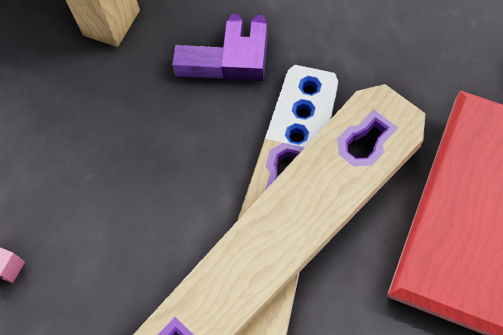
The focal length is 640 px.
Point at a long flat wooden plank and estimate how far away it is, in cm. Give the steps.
Position in the image: (279, 213)
Edges: (229, 229), (288, 283)
Apparent size = √((288 - 229)² + (283 - 229)²) = 80 px
Actual size ≈ 4.0 cm
Distance = focal length · actual size / apparent size = 640 · 4.0 / 80 = 32.0 cm
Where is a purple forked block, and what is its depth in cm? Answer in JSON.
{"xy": [244, 53], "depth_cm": 36.7}
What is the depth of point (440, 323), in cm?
31.8
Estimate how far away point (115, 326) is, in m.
0.32
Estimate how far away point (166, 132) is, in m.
0.36
